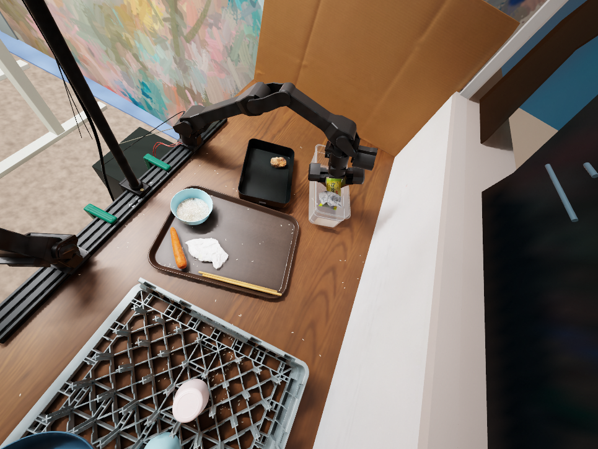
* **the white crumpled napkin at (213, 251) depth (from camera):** 71 cm.
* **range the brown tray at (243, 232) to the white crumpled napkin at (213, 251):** 12 cm.
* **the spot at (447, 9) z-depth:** 75 cm.
